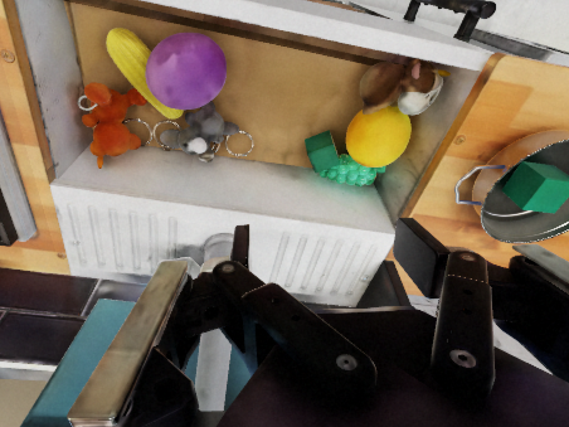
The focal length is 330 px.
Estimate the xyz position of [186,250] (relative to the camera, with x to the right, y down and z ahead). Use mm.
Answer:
(-101, 37, 325)

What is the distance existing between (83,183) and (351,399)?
0.298 m

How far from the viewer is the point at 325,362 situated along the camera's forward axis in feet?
0.235

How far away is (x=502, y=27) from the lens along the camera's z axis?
760mm

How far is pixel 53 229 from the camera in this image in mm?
299

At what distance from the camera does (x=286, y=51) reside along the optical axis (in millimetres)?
298

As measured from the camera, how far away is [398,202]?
0.343 meters

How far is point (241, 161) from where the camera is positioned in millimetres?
377

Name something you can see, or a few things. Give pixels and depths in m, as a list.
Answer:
- purple rounded toy (175,78): 0.254 m
- yellow rounded toy (371,137): 0.305 m
- brown white plush toy (427,78): 0.278 m
- green block (530,183): 0.275 m
- orange plush toy (111,102): 0.294 m

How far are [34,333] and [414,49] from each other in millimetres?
393

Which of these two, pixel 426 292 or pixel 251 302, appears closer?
pixel 251 302

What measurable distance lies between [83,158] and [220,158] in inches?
5.58

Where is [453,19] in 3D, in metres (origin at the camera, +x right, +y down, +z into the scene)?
(0.359, -0.417, 0.742)

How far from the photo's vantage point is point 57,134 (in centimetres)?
26.9

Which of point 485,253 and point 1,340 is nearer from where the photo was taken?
point 1,340

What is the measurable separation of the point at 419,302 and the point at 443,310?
1.055 ft

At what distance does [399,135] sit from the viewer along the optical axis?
30.7cm

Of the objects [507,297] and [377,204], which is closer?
[507,297]
